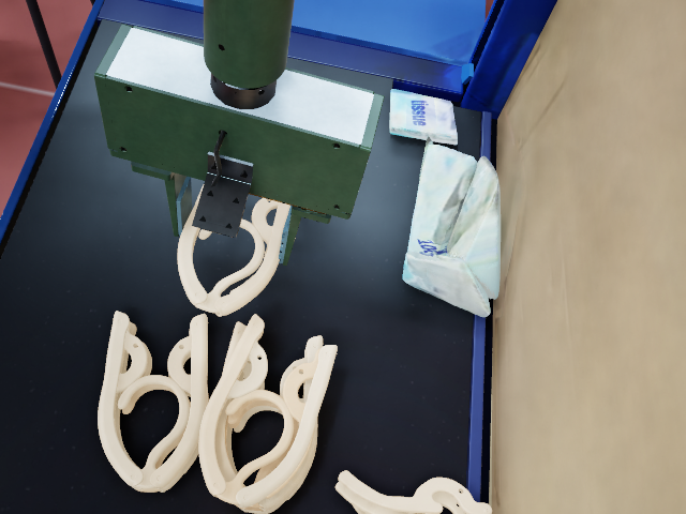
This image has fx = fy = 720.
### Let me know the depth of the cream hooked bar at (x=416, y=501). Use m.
0.506

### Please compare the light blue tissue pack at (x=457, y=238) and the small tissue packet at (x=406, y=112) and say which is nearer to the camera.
light blue tissue pack

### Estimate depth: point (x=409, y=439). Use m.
0.541

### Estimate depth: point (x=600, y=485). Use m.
0.392

